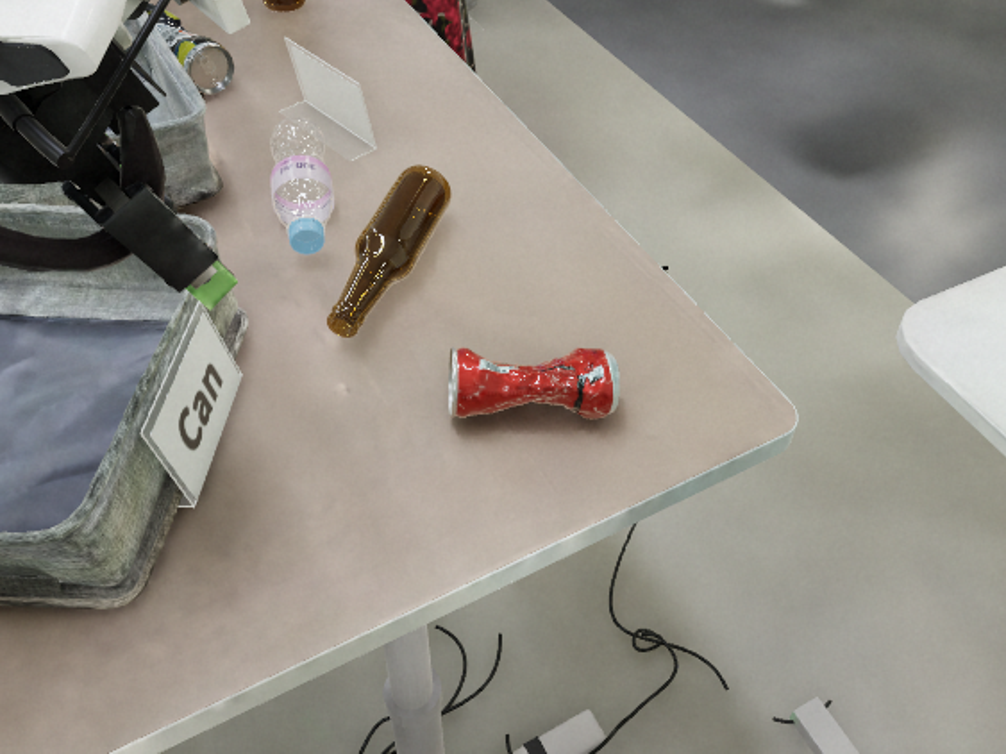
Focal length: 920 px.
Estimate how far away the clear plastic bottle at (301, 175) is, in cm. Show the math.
True span: about 5.1 cm
Endpoints: (271, 175), (330, 175)
Span in the image = 330 - 271 = 59 px
Distance = focal length * true span / span in the image = 920 * 5.1 / 59 = 79.5 cm
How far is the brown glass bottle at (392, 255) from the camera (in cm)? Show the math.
True span: about 5.2 cm
Endpoints: (359, 234), (412, 269)
Span in the image = sqrt((412 - 359)^2 + (269 - 234)^2) = 64 px
Distance = focal length * true span / span in the image = 920 * 5.2 / 64 = 74.8 cm
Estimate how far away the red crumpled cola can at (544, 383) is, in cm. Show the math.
True span: about 12.4 cm
Endpoints: (448, 383), (620, 383)
Span in the image = 620 - 448 = 172 px
Distance = focal length * true span / span in the image = 920 * 12.4 / 172 = 66.3 cm
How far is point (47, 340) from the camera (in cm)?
72.4
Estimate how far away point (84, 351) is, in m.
0.718
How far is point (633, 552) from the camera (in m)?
1.613
